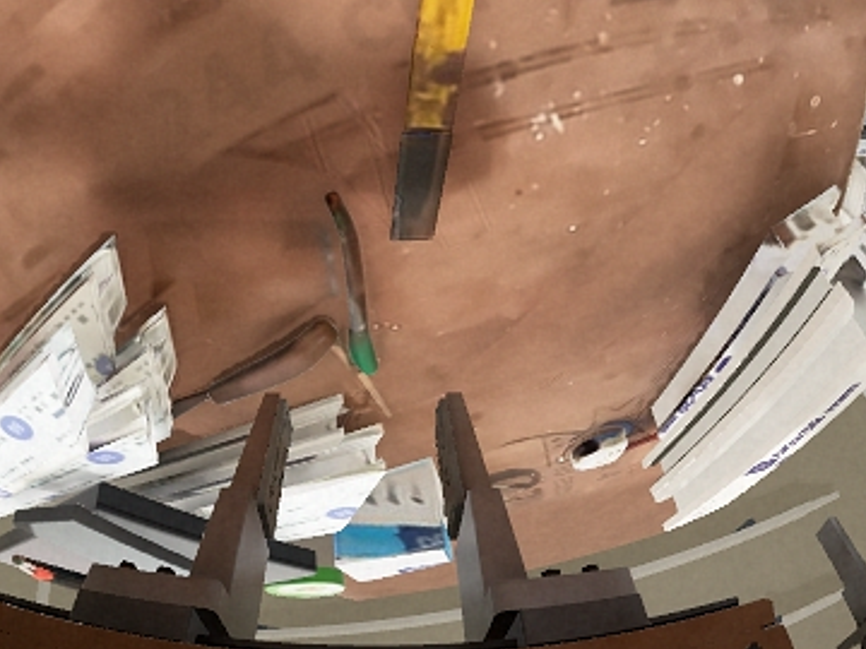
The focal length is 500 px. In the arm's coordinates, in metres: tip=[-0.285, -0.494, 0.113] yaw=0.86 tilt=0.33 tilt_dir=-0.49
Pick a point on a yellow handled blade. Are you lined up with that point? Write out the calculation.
Yellow handled blade: at (434, 99)
Spot straight below the gripper: (346, 175)
Gap right in the image ≈ 0.037 m
Gap up in the image ≈ 0.040 m
Image right, in the arm's axes = (cos(yaw), sin(yaw)) = (cos(0.86), sin(0.86)) = (0.652, 0.758)
Image up, in the arm's axes = (-sin(yaw), cos(yaw)) = (-0.758, 0.652)
Move = gap right · image right + gap up · image up = 0.037 · (0.652, 0.758) + 0.040 · (-0.758, 0.652) = (-0.006, 0.054) m
New position = tip + move = (-0.285, -0.494) + (-0.006, 0.054) = (-0.291, -0.440) m
Distance to move = √((-0.006)² + 0.054²) = 0.054 m
Lined up (within 0.02 m)? 0.054 ≥ 0.02, so no
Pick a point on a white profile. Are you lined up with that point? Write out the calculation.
White profile: at (708, 414)
Spot straight below the gripper: (346, 175)
Gap right in the image ≈ 0.287 m
Gap up in the image ≈ -0.183 m
Image right, in the arm's axes = (cos(yaw), sin(yaw)) = (cos(0.86), sin(0.86)) = (0.652, 0.758)
Image up, in the arm's axes = (-sin(yaw), cos(yaw)) = (-0.758, 0.652)
Move = gap right · image right + gap up · image up = 0.287 · (0.652, 0.758) + (-0.183) · (-0.758, 0.652) = (0.326, 0.098) m
New position = tip + move = (-0.285, -0.494) + (0.326, 0.098) = (0.041, -0.396) m
Distance to move = √(0.326² + 0.098²) = 0.340 m
Lined up (within 0.02 m)? 0.340 ≥ 0.02, so no
